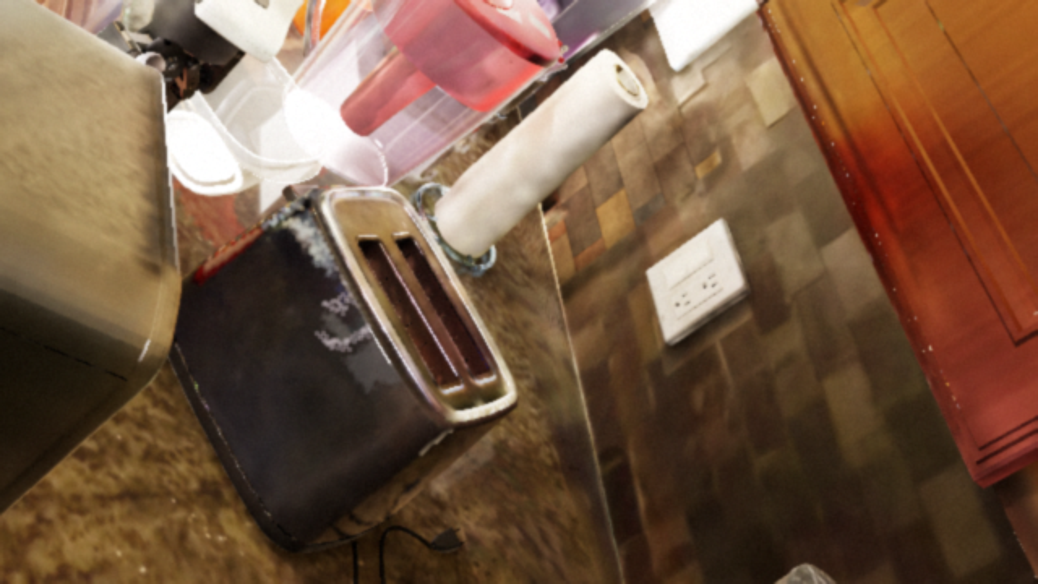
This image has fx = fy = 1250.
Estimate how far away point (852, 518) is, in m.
1.176
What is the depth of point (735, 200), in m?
1.466
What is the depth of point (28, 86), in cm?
50.6
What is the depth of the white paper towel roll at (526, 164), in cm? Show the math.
True size: about 29.0 cm
Edges: (444, 239), (631, 71)
Size in pixels = sqrt((631 - 444)^2 + (239 - 71)^2) = 251 px
Distance from the camera = focal length * true size / size in pixels = 1250 * 29.0 / 251 = 144.4 cm
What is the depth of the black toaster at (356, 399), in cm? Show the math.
True size: about 24.9 cm
Edges: (252, 225), (414, 496)
Size in pixels = sqrt((414 - 252)^2 + (496 - 225)^2) = 316 px
Distance from the camera = focal length * true size / size in pixels = 1250 * 24.9 / 316 = 98.5 cm
